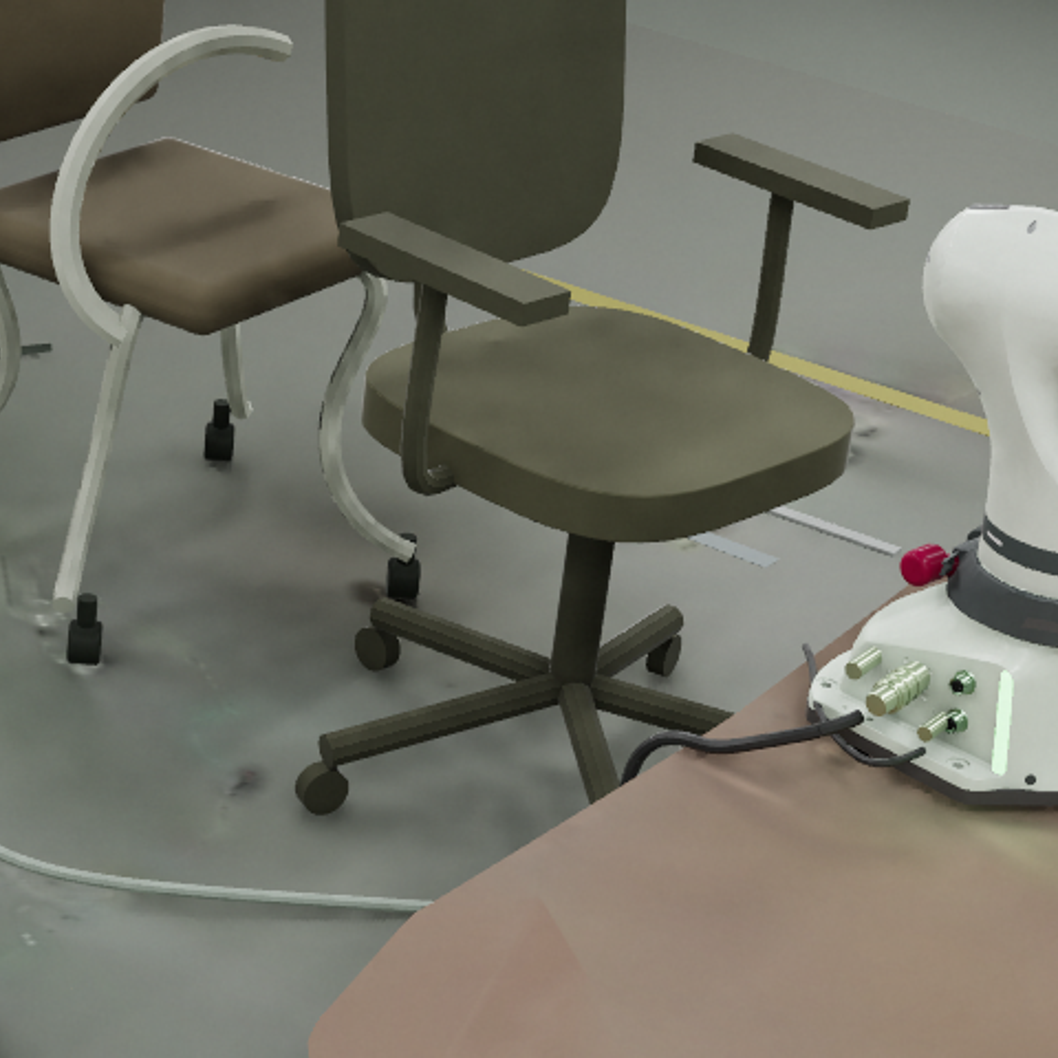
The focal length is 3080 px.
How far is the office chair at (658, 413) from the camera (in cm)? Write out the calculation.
Real span ≈ 55.0 cm
Edges: (361, 403), (855, 421)
Apparent span = √((855 − 361)² + (421 − 403)²) = 494 px
Distance from the camera = focal length × real span / apparent span = 3080 × 55.0 / 494 = 342.9 cm
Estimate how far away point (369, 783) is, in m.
3.53
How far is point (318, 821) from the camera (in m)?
3.44
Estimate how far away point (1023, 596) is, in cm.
210.9
